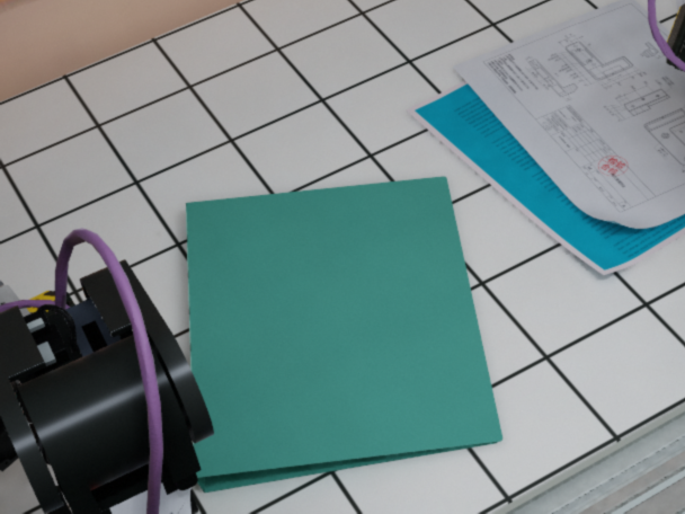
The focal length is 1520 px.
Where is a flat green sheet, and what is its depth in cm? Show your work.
Position in the image: (376, 359)
Edges: (190, 348), (473, 300)
Size in the image = sqrt((473 - 190)^2 + (348 - 300)^2) = 287 px
Actual size ≈ 24.0 cm
Depth = focal length * actual size / size in the image = 1520 * 24.0 / 287 = 127.1 cm
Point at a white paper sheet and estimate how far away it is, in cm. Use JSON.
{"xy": [608, 97], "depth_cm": 146.4}
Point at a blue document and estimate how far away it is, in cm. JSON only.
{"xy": [532, 196], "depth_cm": 137.8}
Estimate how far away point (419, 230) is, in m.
1.357
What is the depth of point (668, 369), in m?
1.225
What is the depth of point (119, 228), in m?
1.401
